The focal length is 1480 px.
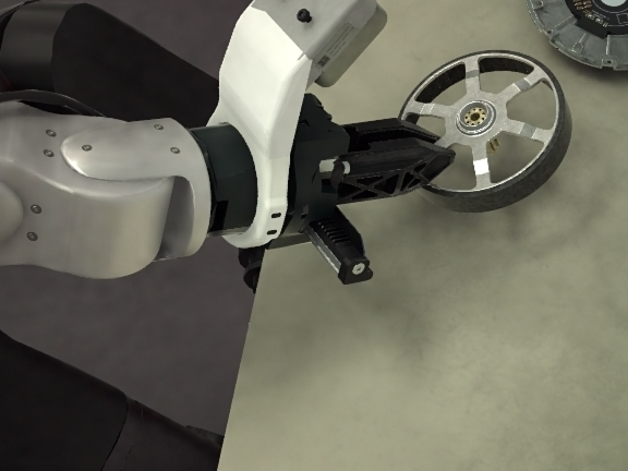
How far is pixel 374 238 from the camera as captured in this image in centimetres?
73.8

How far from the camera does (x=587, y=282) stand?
0.710 m

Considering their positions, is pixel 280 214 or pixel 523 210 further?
pixel 523 210

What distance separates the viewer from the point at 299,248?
0.739m

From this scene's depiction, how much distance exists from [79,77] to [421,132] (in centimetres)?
32.3

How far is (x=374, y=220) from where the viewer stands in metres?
0.744

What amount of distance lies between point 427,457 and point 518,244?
122 mm

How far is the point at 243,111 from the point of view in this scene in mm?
633

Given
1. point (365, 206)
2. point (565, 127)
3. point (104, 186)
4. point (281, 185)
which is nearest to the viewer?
point (104, 186)

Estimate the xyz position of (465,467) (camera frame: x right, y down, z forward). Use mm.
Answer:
(68, 104, 664)

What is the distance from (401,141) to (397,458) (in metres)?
0.146

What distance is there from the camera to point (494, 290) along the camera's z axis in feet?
2.340

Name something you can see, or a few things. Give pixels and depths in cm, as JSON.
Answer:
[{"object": "silver spoked rotor", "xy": [475, 112], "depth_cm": 71.6}]

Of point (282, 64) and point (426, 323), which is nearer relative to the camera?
point (282, 64)

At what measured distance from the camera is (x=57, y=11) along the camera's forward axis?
960 millimetres

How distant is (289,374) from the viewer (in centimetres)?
70.0

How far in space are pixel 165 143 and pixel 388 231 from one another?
158mm

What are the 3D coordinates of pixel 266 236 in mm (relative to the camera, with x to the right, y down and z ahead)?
(-21, 0, 646)
